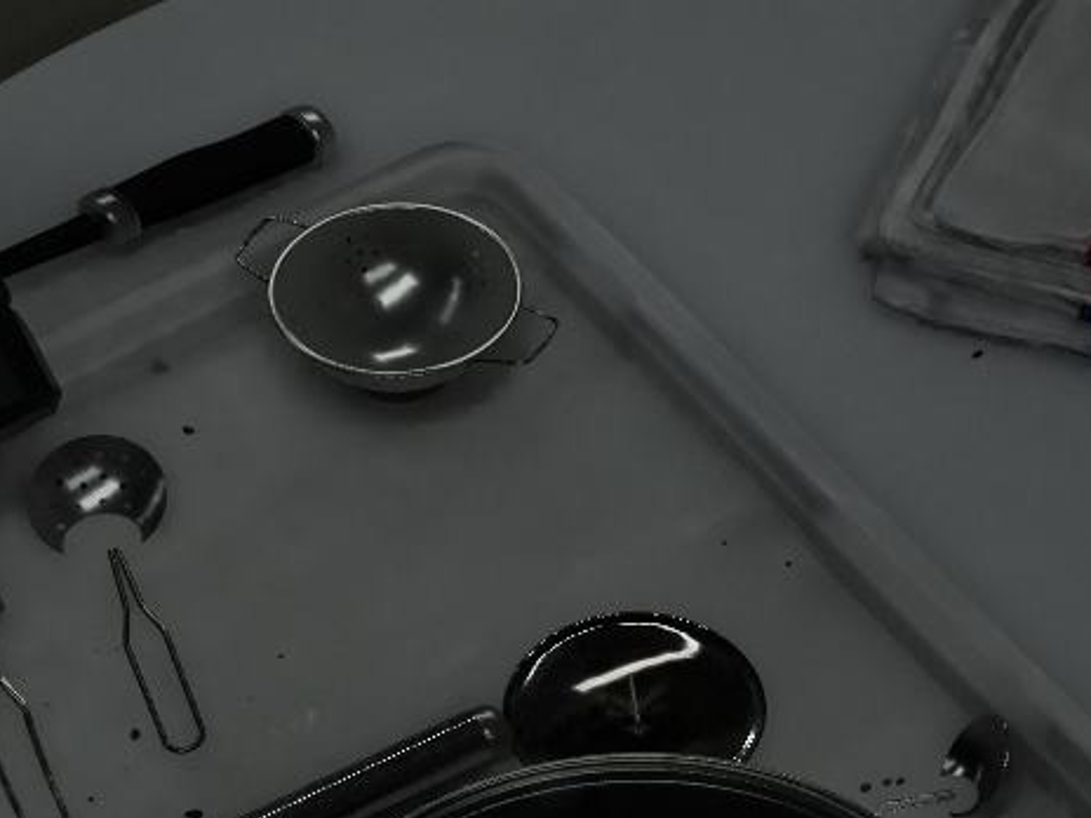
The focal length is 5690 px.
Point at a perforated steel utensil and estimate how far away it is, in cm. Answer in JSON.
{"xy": [45, 473], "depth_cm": 214.3}
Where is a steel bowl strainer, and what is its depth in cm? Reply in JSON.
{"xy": [415, 337], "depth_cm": 219.8}
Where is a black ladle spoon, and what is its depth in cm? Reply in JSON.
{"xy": [114, 210], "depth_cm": 223.4}
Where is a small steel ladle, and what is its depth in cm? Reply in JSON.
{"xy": [986, 734], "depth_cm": 203.1}
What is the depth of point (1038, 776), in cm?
203.0
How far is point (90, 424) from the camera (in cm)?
217.8
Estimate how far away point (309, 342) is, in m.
2.18
